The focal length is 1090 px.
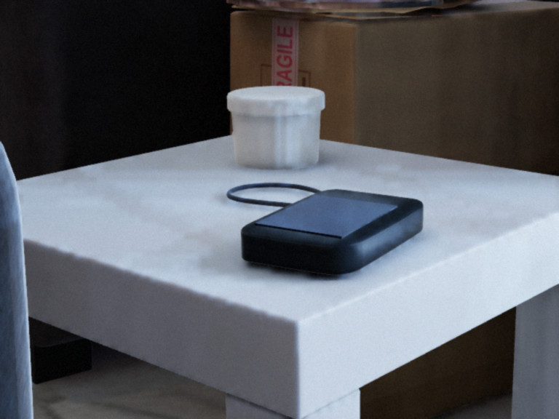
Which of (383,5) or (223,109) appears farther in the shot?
(223,109)

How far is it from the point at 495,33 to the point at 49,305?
2.148 feet

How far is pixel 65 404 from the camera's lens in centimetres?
124.2

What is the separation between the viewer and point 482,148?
45.06 inches

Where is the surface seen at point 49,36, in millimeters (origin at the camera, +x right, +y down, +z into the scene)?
(-237, -179, 1127)

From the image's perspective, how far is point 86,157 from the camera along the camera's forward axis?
1176 millimetres

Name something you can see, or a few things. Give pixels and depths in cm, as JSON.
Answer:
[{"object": "white round container", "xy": [266, 116], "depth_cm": 77.2}, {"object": "black rounded box", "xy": [351, 234], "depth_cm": 54.9}]

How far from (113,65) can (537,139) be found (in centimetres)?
46.4

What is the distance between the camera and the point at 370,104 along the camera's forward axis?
1045 mm

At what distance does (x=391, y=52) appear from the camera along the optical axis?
1.046 m

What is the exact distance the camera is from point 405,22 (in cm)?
104.7

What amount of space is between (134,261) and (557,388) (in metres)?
0.322

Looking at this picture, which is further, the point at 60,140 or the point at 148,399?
the point at 148,399

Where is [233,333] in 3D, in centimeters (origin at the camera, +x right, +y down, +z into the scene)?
(-2.2, 5.8, 51.4)

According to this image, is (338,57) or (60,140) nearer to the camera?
(338,57)

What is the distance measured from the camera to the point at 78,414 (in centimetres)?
121.5

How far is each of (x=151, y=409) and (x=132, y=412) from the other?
0.83 inches

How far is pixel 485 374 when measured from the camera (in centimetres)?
122.5
